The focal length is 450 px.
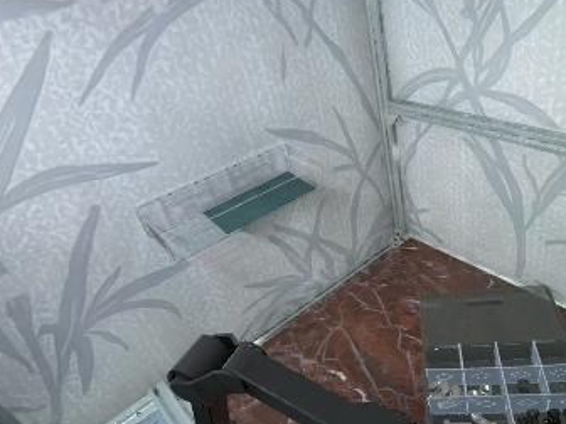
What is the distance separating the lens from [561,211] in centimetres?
86.8

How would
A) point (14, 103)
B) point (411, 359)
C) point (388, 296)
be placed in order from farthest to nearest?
1. point (388, 296)
2. point (411, 359)
3. point (14, 103)

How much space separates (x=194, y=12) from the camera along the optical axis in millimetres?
868

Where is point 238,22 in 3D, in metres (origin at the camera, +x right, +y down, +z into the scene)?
(-0.069, -0.349, 0.916)

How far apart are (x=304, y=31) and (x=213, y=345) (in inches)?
27.64

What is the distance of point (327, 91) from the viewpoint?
1076 mm

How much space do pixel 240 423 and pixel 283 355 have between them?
182 millimetres

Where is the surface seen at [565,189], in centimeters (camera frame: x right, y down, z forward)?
(57.6, -4.7, 84.2)

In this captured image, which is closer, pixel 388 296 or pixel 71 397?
pixel 71 397

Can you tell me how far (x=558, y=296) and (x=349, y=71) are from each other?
2.384ft

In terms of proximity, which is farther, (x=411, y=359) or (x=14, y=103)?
(x=411, y=359)

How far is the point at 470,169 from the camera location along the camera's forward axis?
1.032 meters

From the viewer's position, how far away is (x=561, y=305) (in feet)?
3.092

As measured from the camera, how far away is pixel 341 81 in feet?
3.564

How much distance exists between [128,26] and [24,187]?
0.311 meters

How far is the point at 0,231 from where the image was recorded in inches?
31.99

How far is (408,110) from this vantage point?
3.528 ft

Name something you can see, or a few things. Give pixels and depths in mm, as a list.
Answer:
- grey compartment box [477, 347]: 843 mm
